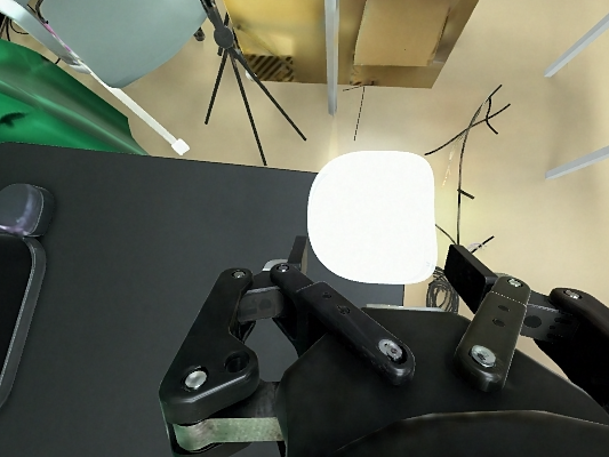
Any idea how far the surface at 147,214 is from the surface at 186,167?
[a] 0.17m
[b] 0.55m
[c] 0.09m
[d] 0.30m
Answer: [c] 0.09m
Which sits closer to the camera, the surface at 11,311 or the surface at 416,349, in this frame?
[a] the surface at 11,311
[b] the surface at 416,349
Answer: [b] the surface at 416,349
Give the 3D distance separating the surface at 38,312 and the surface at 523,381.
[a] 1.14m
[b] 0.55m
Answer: [b] 0.55m
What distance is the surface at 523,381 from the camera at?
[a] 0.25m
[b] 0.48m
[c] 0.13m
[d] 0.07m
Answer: [d] 0.07m
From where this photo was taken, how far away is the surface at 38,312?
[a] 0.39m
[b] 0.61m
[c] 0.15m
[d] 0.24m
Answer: [a] 0.39m
